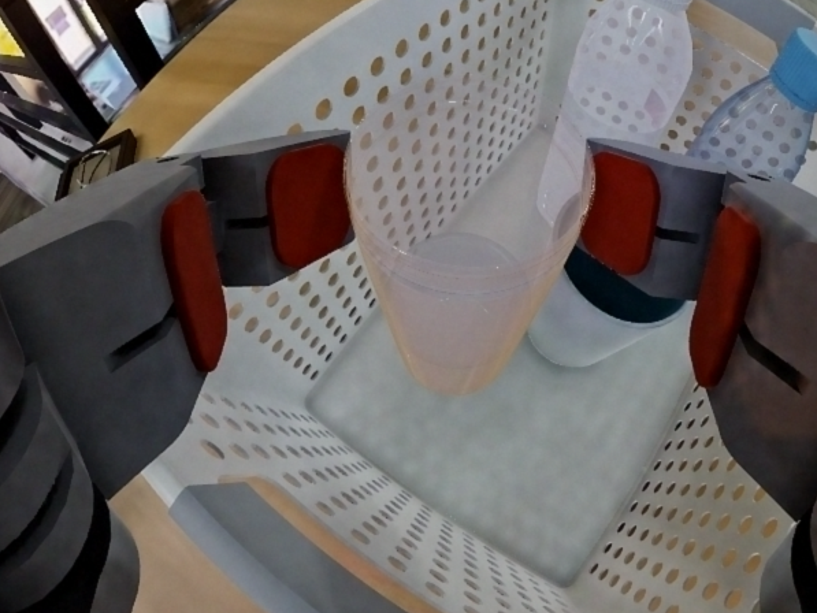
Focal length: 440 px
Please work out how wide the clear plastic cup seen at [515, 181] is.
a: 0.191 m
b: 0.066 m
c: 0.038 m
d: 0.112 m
b
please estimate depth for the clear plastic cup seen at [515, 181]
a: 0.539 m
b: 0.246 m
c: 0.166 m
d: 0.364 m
c
